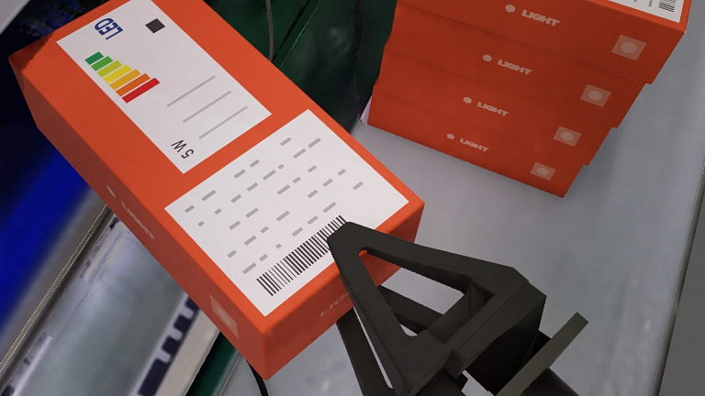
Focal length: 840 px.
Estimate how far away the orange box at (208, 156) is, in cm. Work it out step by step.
Actual span ≈ 10.5 cm
Opposite edges: (128, 229), (292, 82)
Span in the image = sqrt((292 - 128)^2 + (229 - 82)^2) = 220 px
Depth = focal length * actual span / span in the image = 840 * 10.5 / 220 = 40.1 cm
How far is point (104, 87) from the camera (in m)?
0.387
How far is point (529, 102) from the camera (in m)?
0.649
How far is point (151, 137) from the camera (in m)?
0.374
